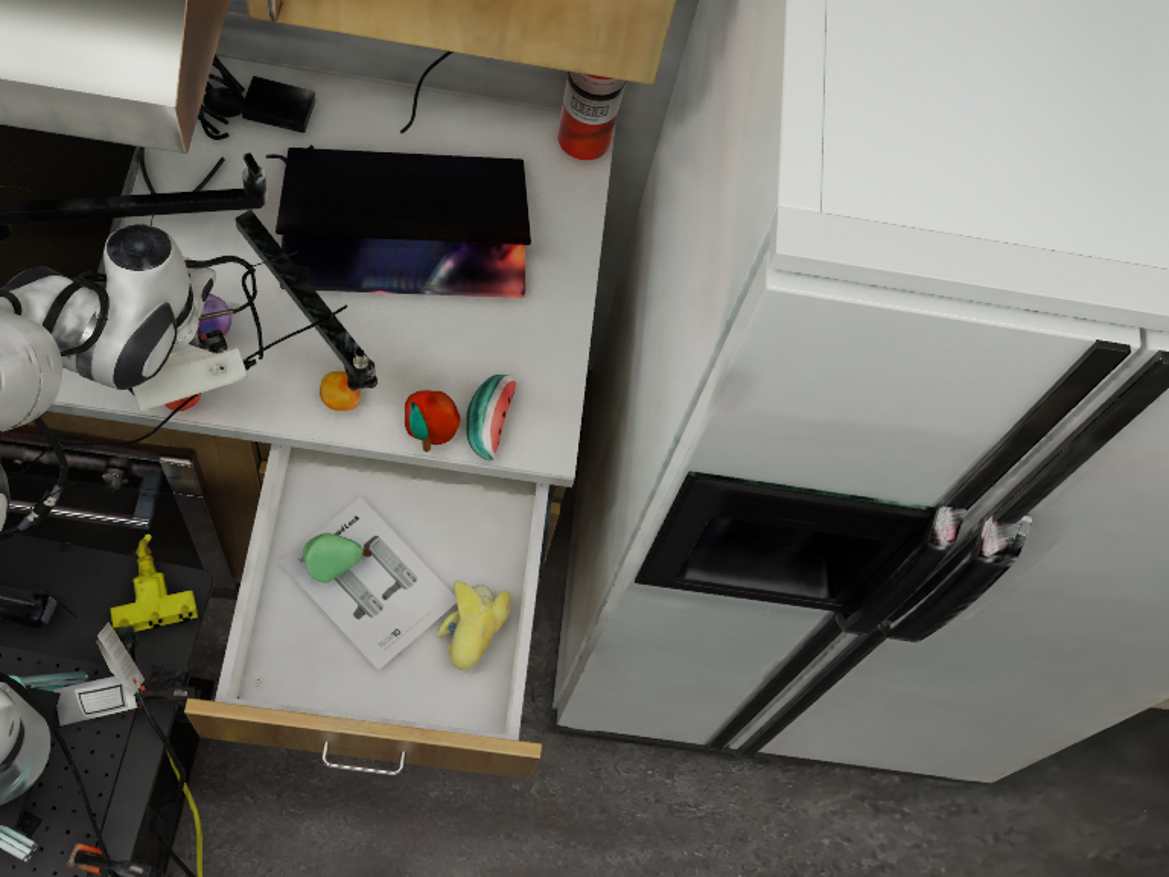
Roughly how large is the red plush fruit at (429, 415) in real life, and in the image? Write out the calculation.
True size ≈ 7.9 cm
Edges: (417, 391), (444, 442)
Size in pixels = sqrt((444 - 417)^2 + (442 - 391)^2) = 58 px
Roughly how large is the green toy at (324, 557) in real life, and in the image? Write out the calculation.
True size ≈ 7.3 cm
Edges: (307, 569), (351, 540)
Size in pixels = sqrt((351 - 307)^2 + (569 - 540)^2) = 53 px
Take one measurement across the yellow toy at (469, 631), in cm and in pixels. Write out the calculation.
True size ≈ 12.4 cm
Edges: (457, 668), (485, 586)
Size in pixels = sqrt((485 - 457)^2 + (668 - 586)^2) = 87 px
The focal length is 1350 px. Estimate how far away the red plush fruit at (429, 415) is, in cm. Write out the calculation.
Depth = focal length * true size / size in pixels = 1350 * 7.9 / 58 = 183.9 cm
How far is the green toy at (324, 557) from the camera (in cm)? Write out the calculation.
Depth = focal length * true size / size in pixels = 1350 * 7.3 / 53 = 185.9 cm
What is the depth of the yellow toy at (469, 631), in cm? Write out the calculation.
Depth = focal length * true size / size in pixels = 1350 * 12.4 / 87 = 192.4 cm
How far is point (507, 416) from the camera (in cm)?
188.2
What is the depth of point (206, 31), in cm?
133.3
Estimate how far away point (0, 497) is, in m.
1.171
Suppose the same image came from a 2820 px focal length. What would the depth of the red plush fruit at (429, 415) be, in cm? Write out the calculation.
Depth = focal length * true size / size in pixels = 2820 * 7.9 / 58 = 384.1 cm
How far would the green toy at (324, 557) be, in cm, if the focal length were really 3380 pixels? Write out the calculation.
Depth = focal length * true size / size in pixels = 3380 * 7.3 / 53 = 465.5 cm
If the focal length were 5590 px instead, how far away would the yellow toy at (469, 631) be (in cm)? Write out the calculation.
Depth = focal length * true size / size in pixels = 5590 * 12.4 / 87 = 796.7 cm
